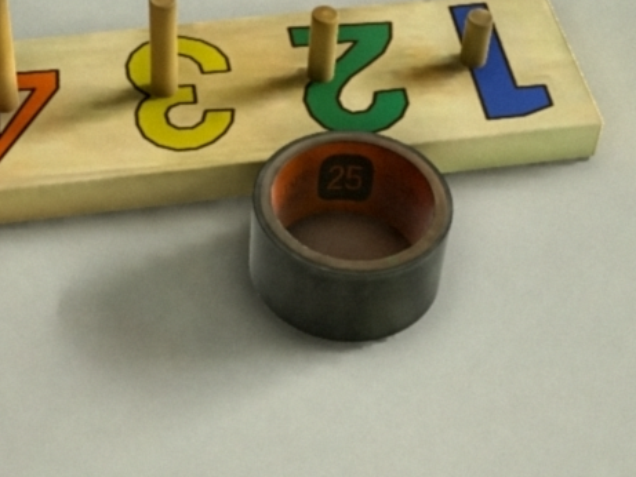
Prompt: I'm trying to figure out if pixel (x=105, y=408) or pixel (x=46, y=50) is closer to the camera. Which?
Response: Pixel (x=105, y=408) is nearer.

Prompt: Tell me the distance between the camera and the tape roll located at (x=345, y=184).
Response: 395 mm, roughly.

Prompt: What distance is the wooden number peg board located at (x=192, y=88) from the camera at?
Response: 409 mm or so.

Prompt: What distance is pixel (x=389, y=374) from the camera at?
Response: About 371 mm from the camera.

